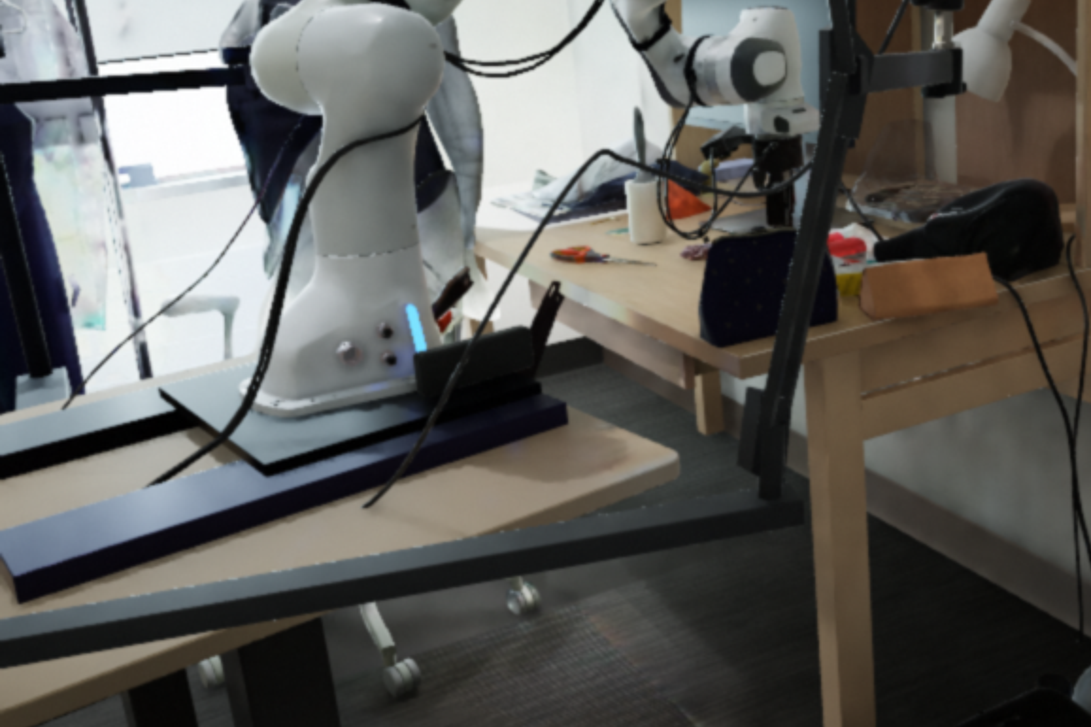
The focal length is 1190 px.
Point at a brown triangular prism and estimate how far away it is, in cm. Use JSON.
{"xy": [973, 272], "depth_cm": 151.7}
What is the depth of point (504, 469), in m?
1.112
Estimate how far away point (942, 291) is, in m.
1.507
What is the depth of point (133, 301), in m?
2.558
